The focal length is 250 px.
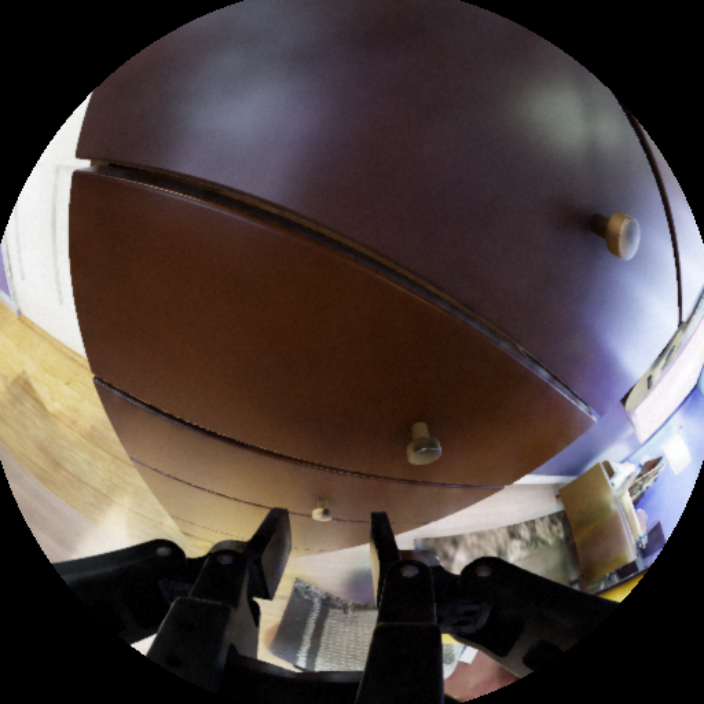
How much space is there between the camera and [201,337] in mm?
79

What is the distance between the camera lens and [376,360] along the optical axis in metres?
0.09

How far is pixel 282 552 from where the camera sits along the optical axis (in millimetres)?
69

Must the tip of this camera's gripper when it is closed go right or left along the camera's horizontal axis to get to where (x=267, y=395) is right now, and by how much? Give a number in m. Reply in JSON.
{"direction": "left", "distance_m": 0.024}

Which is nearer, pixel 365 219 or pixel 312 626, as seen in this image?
pixel 365 219

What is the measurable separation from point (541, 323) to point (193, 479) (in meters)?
0.25

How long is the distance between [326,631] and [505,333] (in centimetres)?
90.1

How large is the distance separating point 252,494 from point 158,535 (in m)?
0.69

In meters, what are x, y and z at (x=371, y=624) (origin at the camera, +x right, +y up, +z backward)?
(0.050, -0.691, -0.371)

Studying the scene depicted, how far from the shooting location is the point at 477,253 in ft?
0.21

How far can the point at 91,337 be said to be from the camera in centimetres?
7.5

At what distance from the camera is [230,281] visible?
0.07 metres

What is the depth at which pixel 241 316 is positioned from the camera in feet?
0.24

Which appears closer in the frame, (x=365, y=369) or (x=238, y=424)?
(x=365, y=369)

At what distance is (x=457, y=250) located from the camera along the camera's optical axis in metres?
0.06

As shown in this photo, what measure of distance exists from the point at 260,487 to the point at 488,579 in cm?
16.8

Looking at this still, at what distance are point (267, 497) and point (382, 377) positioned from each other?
160 millimetres

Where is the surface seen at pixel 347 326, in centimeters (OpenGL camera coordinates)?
(-0.1, 0.8, -7.8)

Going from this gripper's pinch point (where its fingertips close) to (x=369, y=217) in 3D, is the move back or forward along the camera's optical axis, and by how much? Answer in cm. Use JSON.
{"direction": "back", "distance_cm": 3.1}

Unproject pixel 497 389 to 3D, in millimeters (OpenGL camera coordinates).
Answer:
(65, -17, -100)

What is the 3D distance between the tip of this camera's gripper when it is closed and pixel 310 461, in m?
0.05

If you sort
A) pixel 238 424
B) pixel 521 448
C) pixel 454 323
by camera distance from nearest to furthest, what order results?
pixel 454 323 → pixel 238 424 → pixel 521 448

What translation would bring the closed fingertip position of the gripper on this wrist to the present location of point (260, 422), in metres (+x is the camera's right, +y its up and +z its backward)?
(-0.033, 0.042, -0.020)

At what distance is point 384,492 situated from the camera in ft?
0.55

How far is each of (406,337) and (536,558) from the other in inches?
76.76

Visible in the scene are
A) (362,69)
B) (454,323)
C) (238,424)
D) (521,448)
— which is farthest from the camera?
(521,448)
